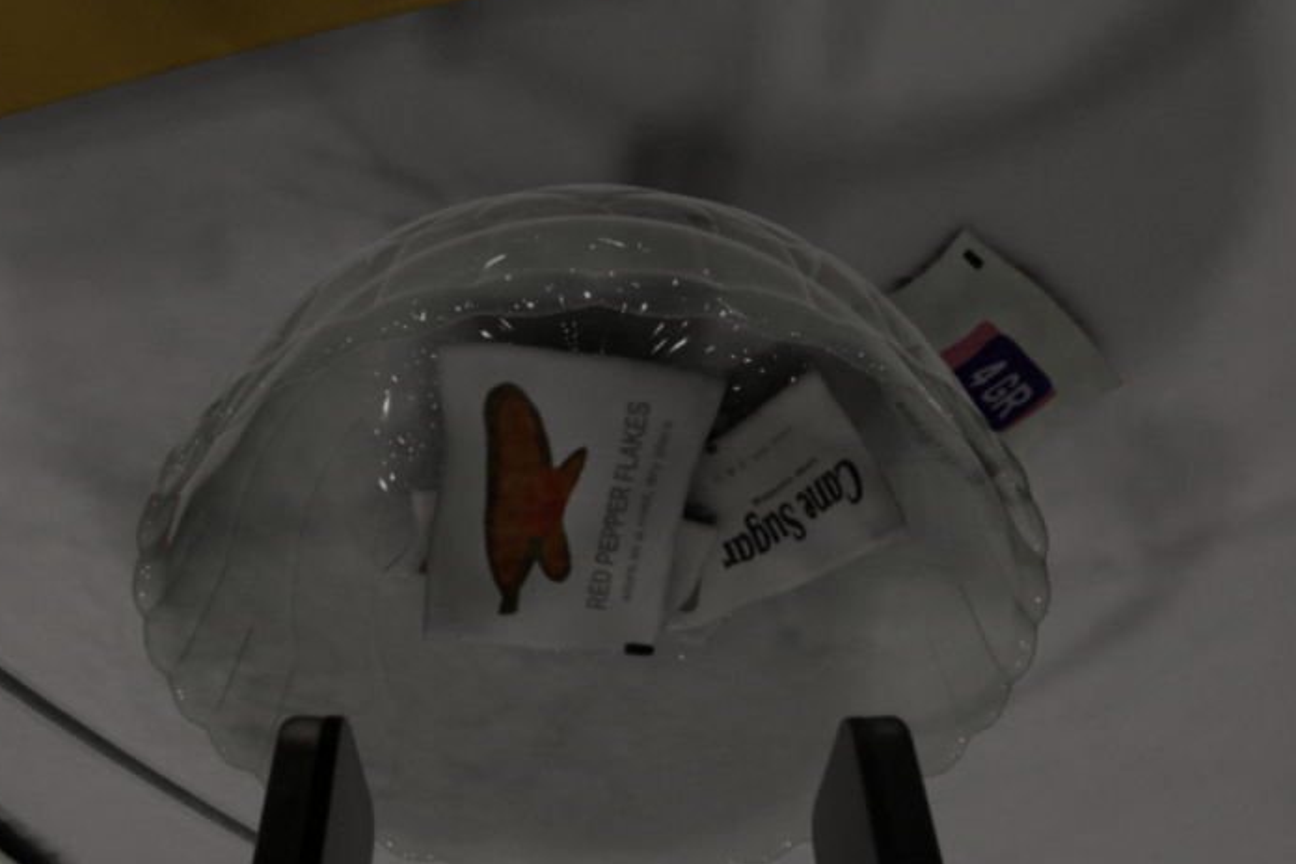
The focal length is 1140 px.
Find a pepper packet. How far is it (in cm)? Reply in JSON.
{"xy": [537, 568], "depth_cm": 18.5}
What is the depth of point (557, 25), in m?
0.154
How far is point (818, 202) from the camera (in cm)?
16.9
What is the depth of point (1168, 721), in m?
0.249
